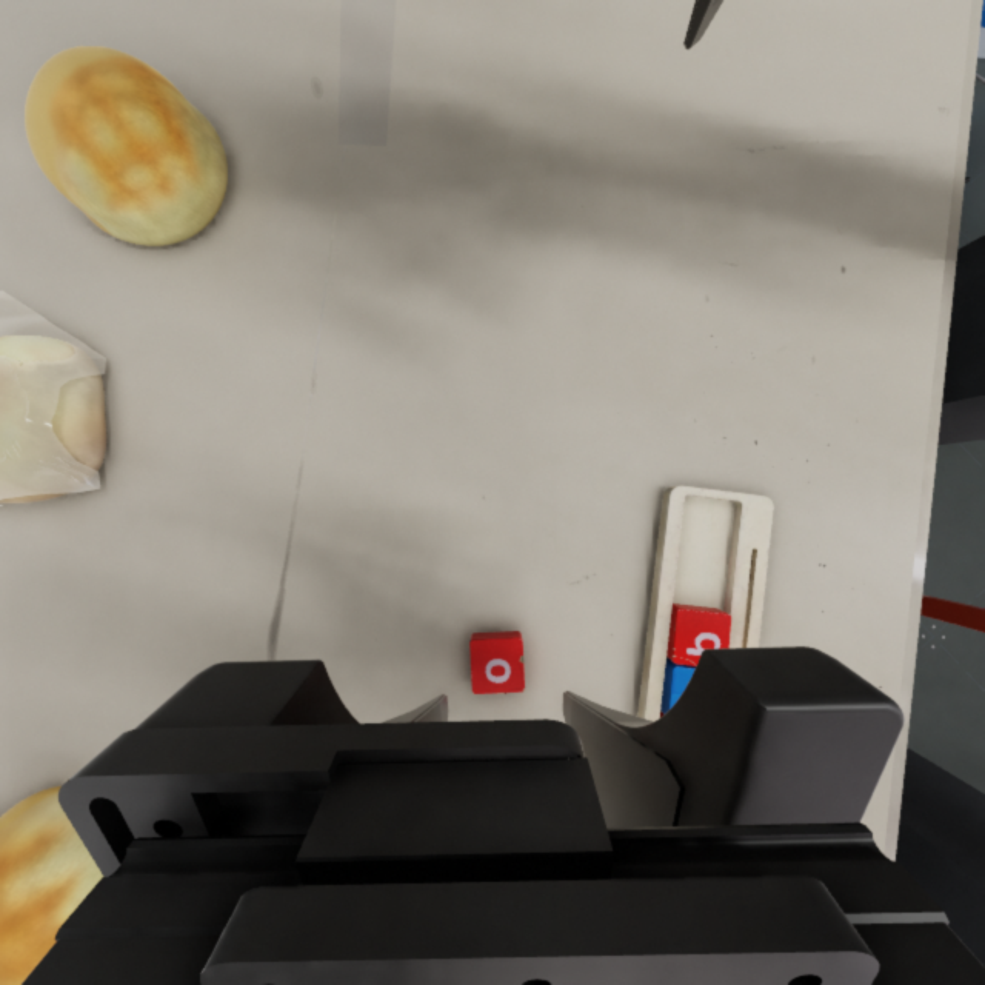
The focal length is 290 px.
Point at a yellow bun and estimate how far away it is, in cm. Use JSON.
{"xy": [134, 116], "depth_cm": 15.7}
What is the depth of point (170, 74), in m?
0.193
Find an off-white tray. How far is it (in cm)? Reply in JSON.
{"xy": [701, 524], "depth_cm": 17.8}
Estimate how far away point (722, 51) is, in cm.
18.8
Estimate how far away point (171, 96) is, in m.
0.166
